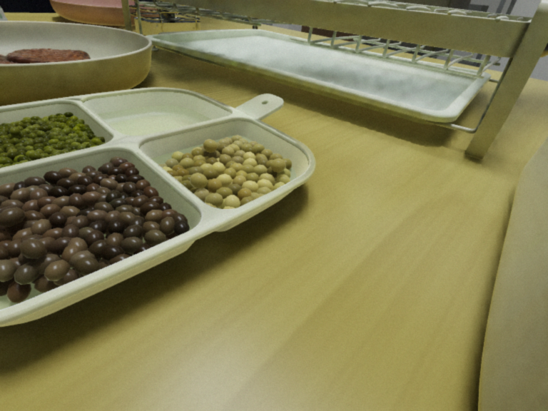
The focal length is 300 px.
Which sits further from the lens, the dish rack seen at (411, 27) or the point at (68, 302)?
The dish rack seen at (411, 27).
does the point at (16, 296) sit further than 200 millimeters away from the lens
No.
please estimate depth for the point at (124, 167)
139 millimeters.
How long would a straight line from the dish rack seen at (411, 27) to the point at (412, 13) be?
8 millimeters.
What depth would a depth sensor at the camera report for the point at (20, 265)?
95 millimeters.
